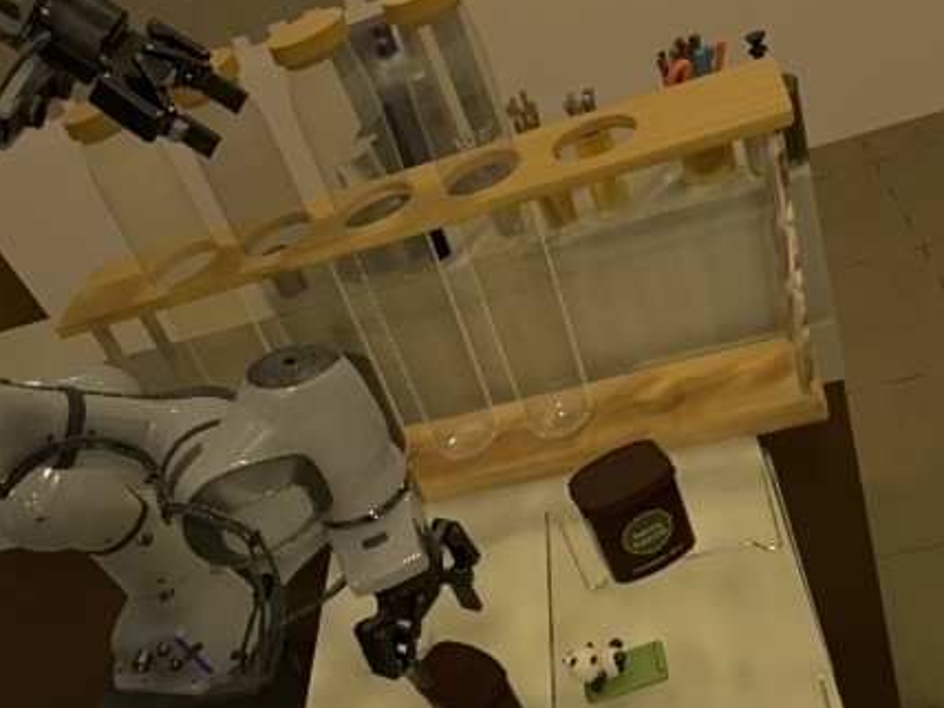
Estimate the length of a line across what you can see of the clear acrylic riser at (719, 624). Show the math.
Actual size ≈ 24.5 cm
Edges: (551, 662), (813, 603)
Apparent size = √((813 - 551)² + (662 - 603)²) = 269 px
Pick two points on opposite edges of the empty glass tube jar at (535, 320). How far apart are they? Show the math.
Actual size ≈ 9.2 cm
Edges: (494, 334), (564, 311)
Apparent size = √((564 - 494)² + (334 - 311)²) = 74 px
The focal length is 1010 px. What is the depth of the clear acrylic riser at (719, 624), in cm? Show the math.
Depth = focal length × actual size / apparent size = 1010 × 24.5 / 269 = 92.0 cm
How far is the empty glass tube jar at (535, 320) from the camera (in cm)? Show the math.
Depth = focal length × actual size / apparent size = 1010 × 9.2 / 74 = 125.6 cm
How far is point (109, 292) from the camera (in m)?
1.300
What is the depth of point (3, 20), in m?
0.810
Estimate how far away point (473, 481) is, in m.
1.368
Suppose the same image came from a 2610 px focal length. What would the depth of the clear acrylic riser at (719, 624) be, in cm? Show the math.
Depth = focal length × actual size / apparent size = 2610 × 24.5 / 269 = 237.7 cm
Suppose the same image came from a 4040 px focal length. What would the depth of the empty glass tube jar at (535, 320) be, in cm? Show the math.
Depth = focal length × actual size / apparent size = 4040 × 9.2 / 74 = 502.3 cm
